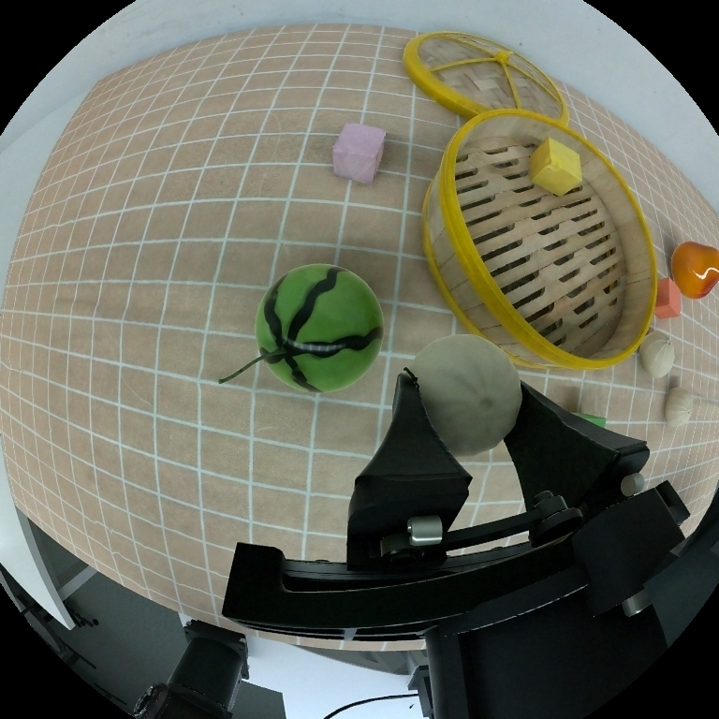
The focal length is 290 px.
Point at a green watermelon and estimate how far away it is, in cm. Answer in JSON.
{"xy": [332, 331], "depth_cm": 13.6}
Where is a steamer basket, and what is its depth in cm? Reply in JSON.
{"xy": [524, 129], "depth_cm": 17.4}
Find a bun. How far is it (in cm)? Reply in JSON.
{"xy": [476, 385], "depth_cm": 9.3}
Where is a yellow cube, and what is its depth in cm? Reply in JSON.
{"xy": [558, 165], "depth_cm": 15.7}
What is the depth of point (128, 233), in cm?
20.6
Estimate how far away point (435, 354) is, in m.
0.104
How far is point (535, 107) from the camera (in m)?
0.196
